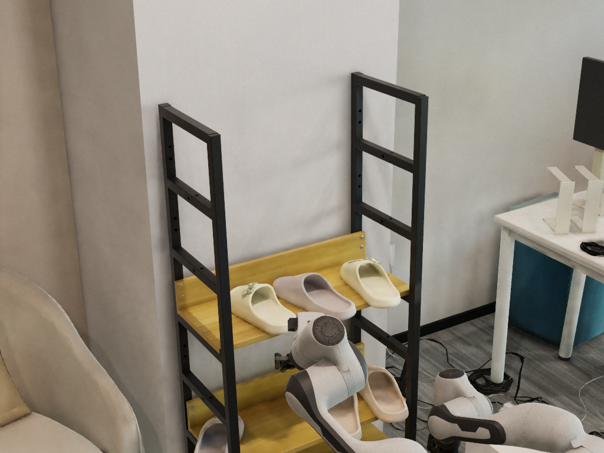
Operator: How far is the shoe rack at (x=229, y=331) from where the picture was taken, in feet?
Robot: 7.1
Operator: Distance, the beige slipper at (x=377, y=391) to the desk stand at (x=563, y=206), in feet?
Robot: 3.1
Operator: Find the distance between the cream slipper at (x=249, y=306) and the grey slipper at (x=310, y=294). Measure in feet.
Robot: 0.6
Operator: The cream slipper at (x=249, y=306) is how far from the camera, in feet?
Robot: 7.5
Operator: What's the spatial distance between the spot at (x=5, y=442) and the shoe rack at (x=229, y=331), in feet?
Robot: 2.7
